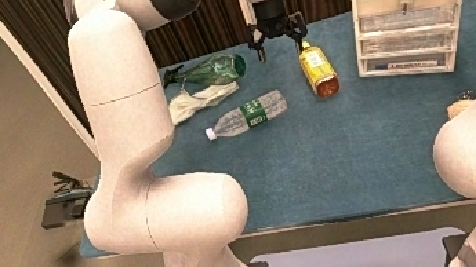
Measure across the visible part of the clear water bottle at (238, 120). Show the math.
Actual size ≈ 20.8 cm
Edge pixels: (213, 133), (283, 98)
Apparent size = sqrt((283 - 213)^2 + (133 - 98)^2) = 78 px
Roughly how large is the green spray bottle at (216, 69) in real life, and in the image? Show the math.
Actual size ≈ 18.8 cm
Edge pixels: (187, 69), (245, 69)
Apparent size = 245 - 187 = 58 px
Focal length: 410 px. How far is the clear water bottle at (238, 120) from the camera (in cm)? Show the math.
Depth = focal length * actual size / apparent size = 410 * 20.8 / 78 = 109.3 cm
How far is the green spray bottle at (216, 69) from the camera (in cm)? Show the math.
Depth = focal length * actual size / apparent size = 410 * 18.8 / 58 = 132.9 cm
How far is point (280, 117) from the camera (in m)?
1.124
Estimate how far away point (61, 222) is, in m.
2.166
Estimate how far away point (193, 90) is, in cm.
134.6
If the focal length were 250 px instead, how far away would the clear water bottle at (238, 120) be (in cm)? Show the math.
Depth = focal length * actual size / apparent size = 250 * 20.8 / 78 = 66.7 cm
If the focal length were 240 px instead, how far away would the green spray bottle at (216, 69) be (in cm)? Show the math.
Depth = focal length * actual size / apparent size = 240 * 18.8 / 58 = 77.8 cm
